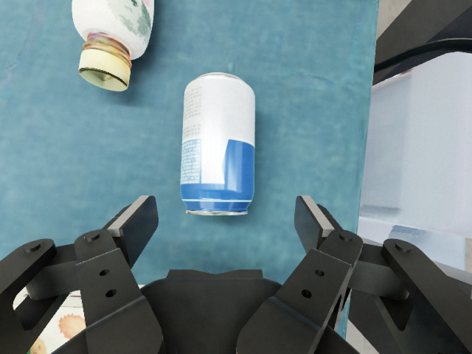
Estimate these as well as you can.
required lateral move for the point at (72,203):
left
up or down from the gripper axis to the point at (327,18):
up
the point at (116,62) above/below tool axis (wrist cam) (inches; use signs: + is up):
3.7
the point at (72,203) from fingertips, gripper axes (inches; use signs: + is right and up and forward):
-6.5, -1.5, 2.9
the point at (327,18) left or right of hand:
right
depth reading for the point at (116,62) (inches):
7.3
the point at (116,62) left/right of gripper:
left
